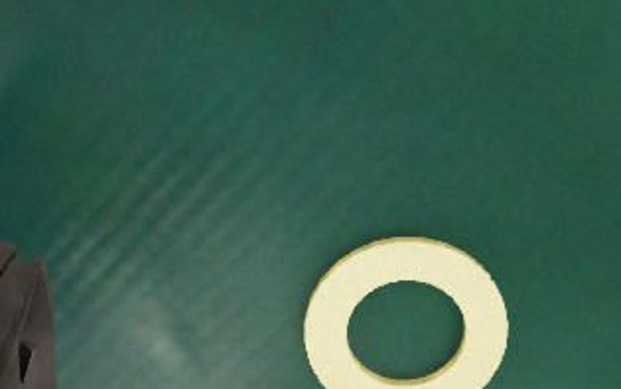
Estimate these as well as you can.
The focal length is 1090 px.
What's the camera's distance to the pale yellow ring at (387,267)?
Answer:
12 cm
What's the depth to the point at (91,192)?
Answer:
12 cm
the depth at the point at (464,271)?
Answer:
12 cm
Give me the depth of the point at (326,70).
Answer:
12 cm
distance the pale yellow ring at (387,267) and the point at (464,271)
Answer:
1 cm
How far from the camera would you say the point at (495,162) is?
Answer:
12 cm
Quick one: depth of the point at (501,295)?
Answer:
13 cm
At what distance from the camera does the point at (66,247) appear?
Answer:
12 cm
